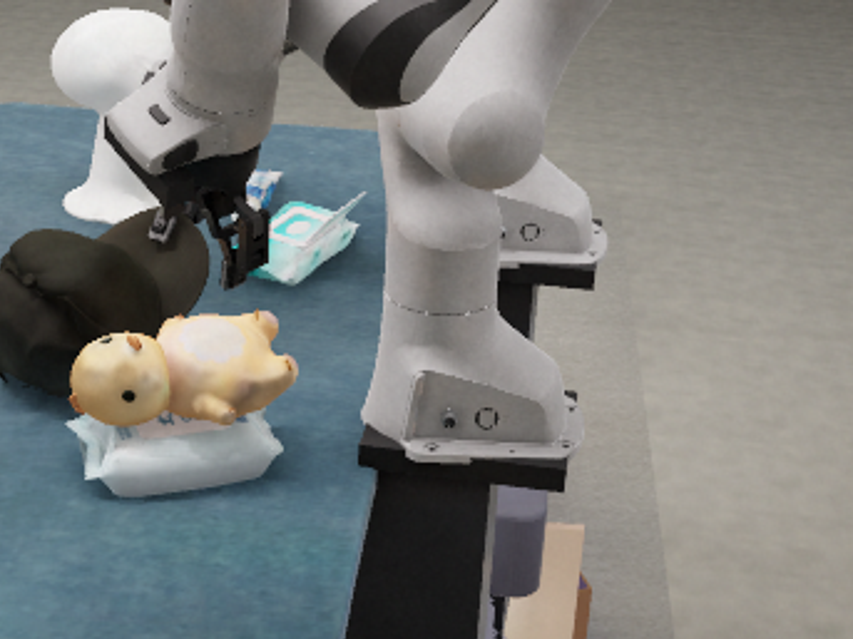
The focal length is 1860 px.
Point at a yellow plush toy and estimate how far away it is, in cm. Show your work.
Position in the image: (192, 354)
Edges: (71, 382), (295, 361)
Apparent size = √((295 − 71)² + (382 − 361)²) = 225 px
Actual size ≈ 21.3 cm
Depth = focal length × actual size / apparent size = 1860 × 21.3 / 225 = 176.1 cm
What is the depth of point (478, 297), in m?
1.78
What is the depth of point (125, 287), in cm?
187.8
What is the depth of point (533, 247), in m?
2.26
